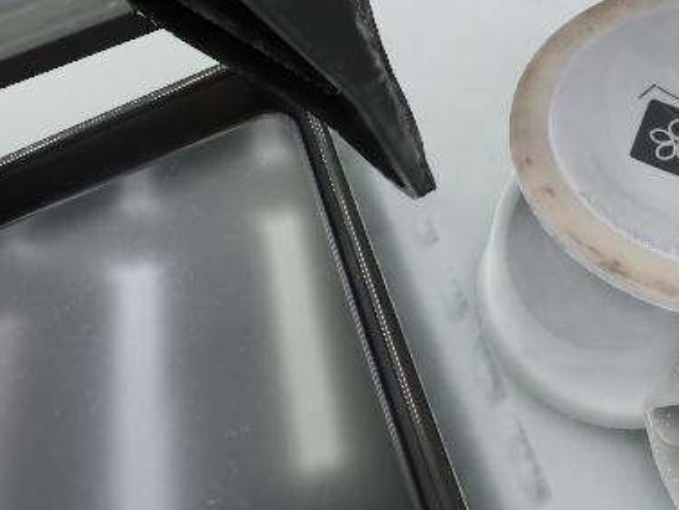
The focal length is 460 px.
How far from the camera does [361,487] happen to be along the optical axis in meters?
0.15

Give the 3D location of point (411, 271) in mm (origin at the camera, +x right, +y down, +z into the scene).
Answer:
(29, 6, 176)

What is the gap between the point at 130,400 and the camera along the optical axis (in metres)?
0.19

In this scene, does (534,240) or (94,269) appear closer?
(534,240)

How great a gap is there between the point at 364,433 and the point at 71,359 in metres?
0.13

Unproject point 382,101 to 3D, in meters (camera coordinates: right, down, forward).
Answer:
(0.008, -0.028, 0.082)

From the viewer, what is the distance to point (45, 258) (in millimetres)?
233

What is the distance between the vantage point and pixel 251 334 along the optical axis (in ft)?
0.61

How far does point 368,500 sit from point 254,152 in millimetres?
150

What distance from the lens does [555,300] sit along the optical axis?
95 millimetres

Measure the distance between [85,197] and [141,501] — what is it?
141 millimetres

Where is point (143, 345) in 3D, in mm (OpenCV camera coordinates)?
(-76, 35, 199)

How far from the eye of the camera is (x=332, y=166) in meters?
0.17

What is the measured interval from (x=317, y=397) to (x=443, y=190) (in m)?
0.09

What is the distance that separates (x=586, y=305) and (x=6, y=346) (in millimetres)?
232

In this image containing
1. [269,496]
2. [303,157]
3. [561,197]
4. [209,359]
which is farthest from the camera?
[303,157]

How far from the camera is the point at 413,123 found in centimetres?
9.0

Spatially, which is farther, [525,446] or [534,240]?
[525,446]

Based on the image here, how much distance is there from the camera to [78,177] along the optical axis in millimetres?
238

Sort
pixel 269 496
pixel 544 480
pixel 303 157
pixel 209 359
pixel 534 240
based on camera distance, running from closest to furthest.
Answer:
pixel 534 240, pixel 544 480, pixel 269 496, pixel 209 359, pixel 303 157

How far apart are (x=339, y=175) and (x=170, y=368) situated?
0.10 m

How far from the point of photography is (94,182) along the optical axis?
0.789 ft

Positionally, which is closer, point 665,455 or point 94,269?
point 665,455
